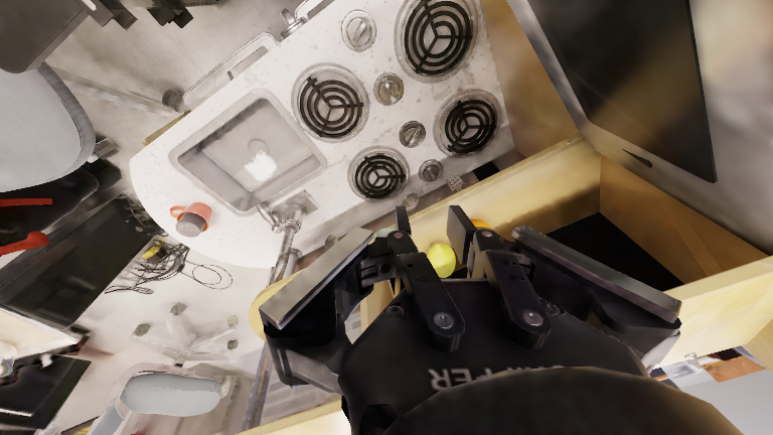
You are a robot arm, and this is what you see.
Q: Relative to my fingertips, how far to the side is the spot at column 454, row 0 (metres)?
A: Maybe 0.082 metres right.
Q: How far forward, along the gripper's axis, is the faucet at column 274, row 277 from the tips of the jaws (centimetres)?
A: About 21.1 centimetres.
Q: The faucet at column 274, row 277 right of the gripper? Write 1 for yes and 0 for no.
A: 0
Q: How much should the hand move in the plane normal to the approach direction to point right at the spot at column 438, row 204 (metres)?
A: It's 0.042 metres right and 0.053 metres down.
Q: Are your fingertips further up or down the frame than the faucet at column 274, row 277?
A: The fingertips are further up in the frame.
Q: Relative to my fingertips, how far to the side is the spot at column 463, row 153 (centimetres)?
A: I'd say 14.4 centimetres right.
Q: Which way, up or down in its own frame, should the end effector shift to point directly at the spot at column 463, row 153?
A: It's down in the gripper's frame.
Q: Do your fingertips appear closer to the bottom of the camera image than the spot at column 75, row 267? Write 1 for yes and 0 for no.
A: 0.
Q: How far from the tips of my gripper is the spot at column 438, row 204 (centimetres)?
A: Approximately 15.4 centimetres.
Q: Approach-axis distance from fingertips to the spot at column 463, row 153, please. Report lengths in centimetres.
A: Around 38.6 centimetres forward.
